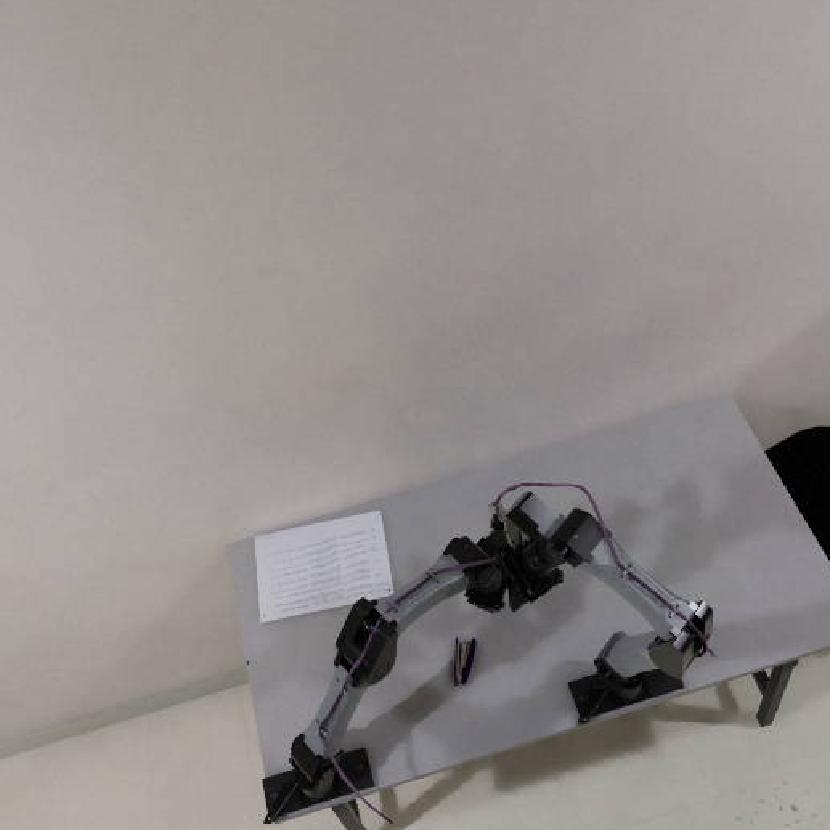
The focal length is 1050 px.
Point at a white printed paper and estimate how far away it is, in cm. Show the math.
Location: (315, 573)
Edges: (257, 579), (386, 552)
Size in the image = sqrt((386 - 257)**2 + (579 - 552)**2) = 132 px
Physical size ~ 29.2 cm
Distance = focal length * physical size / size in the image = 1050 * 29.2 / 132 = 232.3 cm
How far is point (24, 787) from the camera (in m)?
2.843
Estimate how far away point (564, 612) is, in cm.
214.6
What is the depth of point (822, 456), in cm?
240.7
